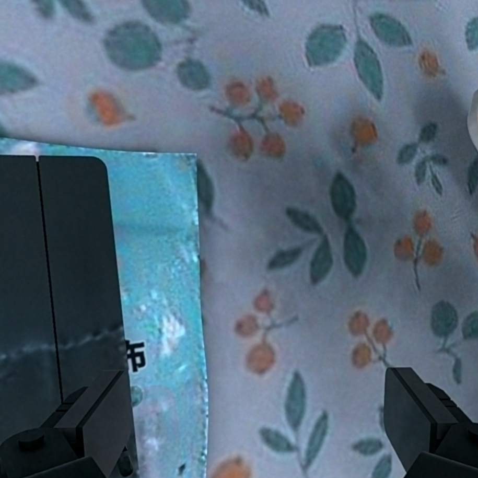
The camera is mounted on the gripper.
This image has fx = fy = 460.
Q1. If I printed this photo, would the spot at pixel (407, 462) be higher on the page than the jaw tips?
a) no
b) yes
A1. a

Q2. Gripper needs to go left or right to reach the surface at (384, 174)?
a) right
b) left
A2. a

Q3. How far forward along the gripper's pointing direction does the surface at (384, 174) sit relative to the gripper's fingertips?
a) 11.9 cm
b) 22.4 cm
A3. b

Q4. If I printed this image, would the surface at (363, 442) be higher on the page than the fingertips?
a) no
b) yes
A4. a

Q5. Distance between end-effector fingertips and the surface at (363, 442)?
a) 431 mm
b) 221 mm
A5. b

